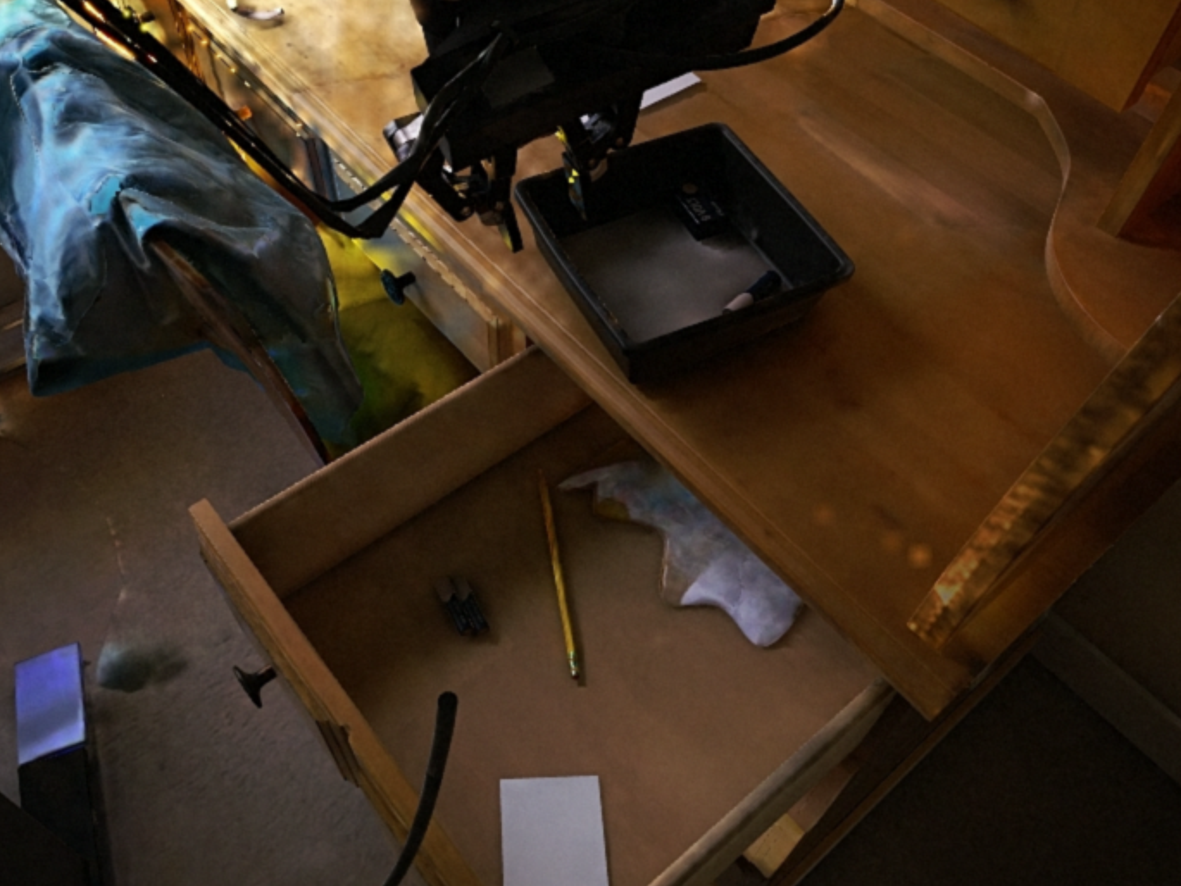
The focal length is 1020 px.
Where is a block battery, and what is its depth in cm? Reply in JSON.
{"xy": [699, 202], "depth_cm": 72.8}
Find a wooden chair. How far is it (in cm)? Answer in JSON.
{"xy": [218, 316], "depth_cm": 67.5}
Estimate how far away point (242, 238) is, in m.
0.701
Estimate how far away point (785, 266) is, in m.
0.704
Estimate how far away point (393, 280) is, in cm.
80.2
